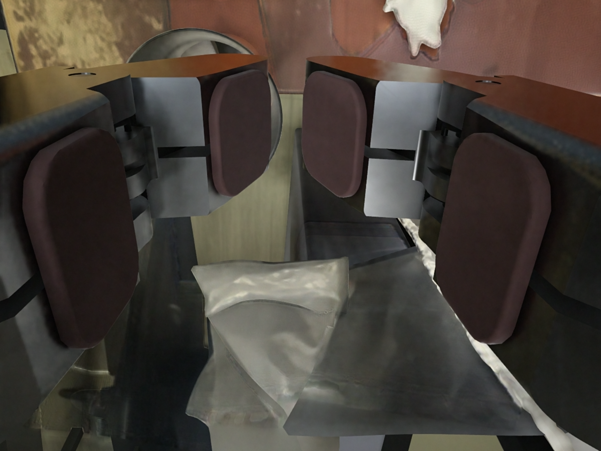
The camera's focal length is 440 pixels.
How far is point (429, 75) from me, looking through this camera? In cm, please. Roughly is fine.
I'd say 10 centimeters.
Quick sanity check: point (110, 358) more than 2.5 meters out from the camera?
Nope
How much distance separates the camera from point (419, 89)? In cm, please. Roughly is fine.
The camera is 10 centimeters from point (419, 89).
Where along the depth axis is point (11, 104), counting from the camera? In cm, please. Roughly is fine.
About 6 centimeters.
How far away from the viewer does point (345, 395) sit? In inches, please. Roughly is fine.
Maybe 12 inches.
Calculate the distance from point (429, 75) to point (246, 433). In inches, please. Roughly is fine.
20 inches or so.
